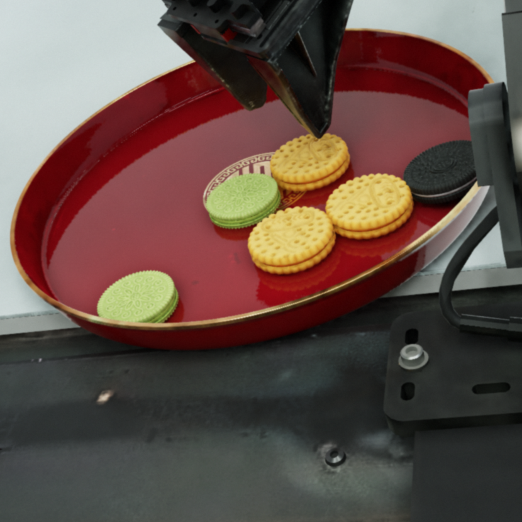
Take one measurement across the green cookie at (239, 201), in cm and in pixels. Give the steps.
Physical size ≈ 4.3 cm
Endpoints: (208, 212), (278, 189)
Apparent size = sqrt((278 - 208)^2 + (212 - 189)^2) = 74 px
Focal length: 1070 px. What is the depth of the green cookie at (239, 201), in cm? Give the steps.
Depth = focal length * physical size / apparent size = 1070 * 4.3 / 74 = 62.2 cm
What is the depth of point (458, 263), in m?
0.453
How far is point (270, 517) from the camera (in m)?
0.453
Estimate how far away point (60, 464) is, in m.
0.513
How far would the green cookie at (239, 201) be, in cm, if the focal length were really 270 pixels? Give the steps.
Depth = focal length * physical size / apparent size = 270 * 4.3 / 74 = 15.7 cm
